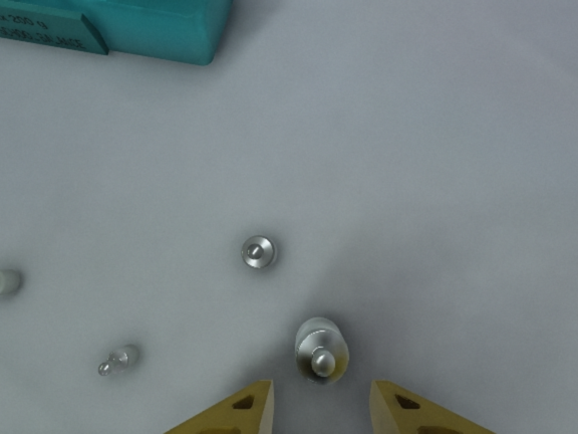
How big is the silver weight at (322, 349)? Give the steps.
True span ≈ 2.4 cm
Edges: (322, 317), (322, 384)
Span in pixels = 384 − 317 = 67 px
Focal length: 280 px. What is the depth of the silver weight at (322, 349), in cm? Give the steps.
Depth = focal length × true span ÷ span in pixels = 280 × 2.4 ÷ 67 = 10.0 cm
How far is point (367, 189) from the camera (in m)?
0.13
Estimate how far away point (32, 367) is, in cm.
11.7
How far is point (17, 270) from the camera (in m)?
0.12
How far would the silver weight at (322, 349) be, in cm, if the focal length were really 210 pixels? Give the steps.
Depth = focal length × true span ÷ span in pixels = 210 × 2.4 ÷ 67 = 7.5 cm
